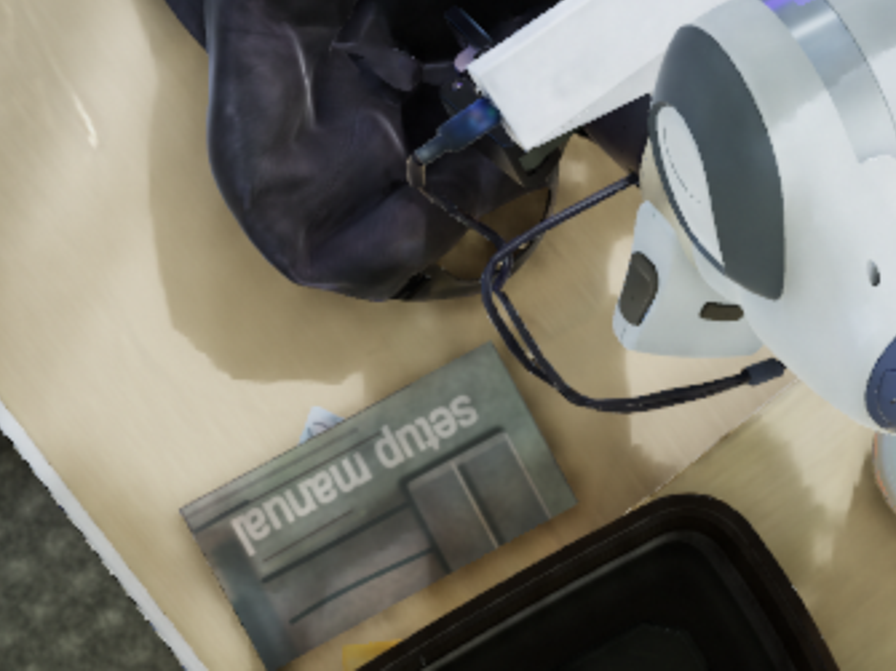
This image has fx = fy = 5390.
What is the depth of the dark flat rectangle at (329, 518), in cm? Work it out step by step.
True size ≈ 15.3 cm
Edges: (216, 581), (529, 410)
Apparent size = √((529 − 216)² + (581 − 410)²) = 357 px
Depth = focal length × true size / apparent size = 5390 × 15.3 / 357 = 231.0 cm
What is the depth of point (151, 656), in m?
2.99
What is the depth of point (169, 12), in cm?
233.1
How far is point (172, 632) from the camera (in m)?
2.30
